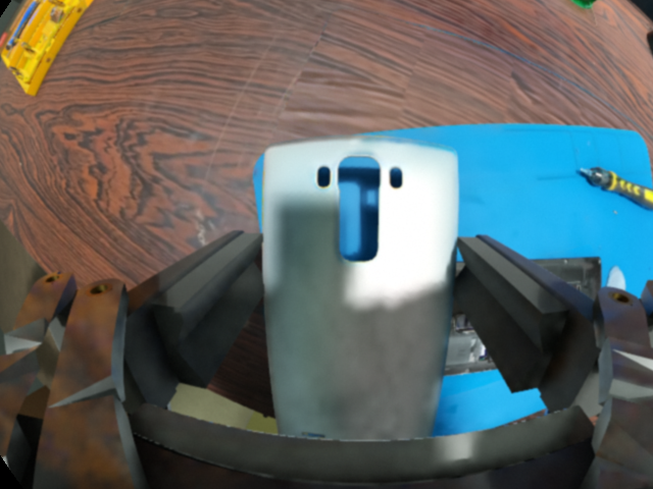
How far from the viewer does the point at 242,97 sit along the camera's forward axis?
5.78 inches

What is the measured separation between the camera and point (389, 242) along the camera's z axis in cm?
9.3

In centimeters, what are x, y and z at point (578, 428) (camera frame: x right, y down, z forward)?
(2.8, 2.1, 1.8)

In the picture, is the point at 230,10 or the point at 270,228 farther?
the point at 230,10

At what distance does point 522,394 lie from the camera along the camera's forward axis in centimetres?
14.4

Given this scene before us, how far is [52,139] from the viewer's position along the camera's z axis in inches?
6.57

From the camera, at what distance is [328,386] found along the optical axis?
0.330 feet

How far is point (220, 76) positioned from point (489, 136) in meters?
0.164

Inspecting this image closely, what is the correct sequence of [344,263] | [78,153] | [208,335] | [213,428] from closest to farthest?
1. [213,428]
2. [208,335]
3. [344,263]
4. [78,153]

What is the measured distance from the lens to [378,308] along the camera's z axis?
0.095m

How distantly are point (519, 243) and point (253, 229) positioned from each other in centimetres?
15.1

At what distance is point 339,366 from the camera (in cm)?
9.9

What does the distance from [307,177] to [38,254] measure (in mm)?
296

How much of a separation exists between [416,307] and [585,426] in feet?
0.254

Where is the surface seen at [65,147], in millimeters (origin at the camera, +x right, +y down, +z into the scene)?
(-231, -81, 165)

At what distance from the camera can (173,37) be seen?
147 millimetres

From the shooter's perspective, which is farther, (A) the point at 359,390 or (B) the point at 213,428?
(A) the point at 359,390

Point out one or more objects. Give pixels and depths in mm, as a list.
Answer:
- phone back cover [328,328]: 98 mm
